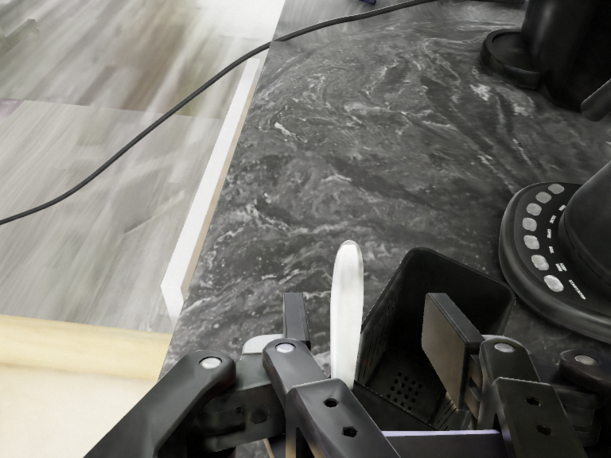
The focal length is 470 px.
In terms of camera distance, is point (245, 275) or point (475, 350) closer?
point (475, 350)

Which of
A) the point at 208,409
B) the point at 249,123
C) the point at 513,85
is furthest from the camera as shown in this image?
the point at 513,85

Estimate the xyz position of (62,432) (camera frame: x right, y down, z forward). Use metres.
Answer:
(-0.226, 0.189, 0.437)

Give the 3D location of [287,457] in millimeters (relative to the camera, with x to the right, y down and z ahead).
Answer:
(-4, 49, 101)

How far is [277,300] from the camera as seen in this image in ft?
1.21

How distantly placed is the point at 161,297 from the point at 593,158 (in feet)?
3.86

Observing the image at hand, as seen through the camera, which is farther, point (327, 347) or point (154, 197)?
point (154, 197)

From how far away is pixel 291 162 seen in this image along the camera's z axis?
1.589 ft

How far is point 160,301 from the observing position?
1.38 metres

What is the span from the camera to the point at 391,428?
0.705 ft

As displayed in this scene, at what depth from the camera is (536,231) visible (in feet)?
1.29

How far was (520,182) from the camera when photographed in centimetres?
47.9

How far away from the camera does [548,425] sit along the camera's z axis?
8.6 cm

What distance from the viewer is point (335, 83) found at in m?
0.60

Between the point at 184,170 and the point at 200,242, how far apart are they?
53.44 inches

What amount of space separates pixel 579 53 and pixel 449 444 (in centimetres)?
56.9

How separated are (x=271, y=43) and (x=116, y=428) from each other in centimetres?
64.7

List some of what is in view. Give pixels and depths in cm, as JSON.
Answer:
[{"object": "drip tray", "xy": [507, 48], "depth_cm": 64.4}]
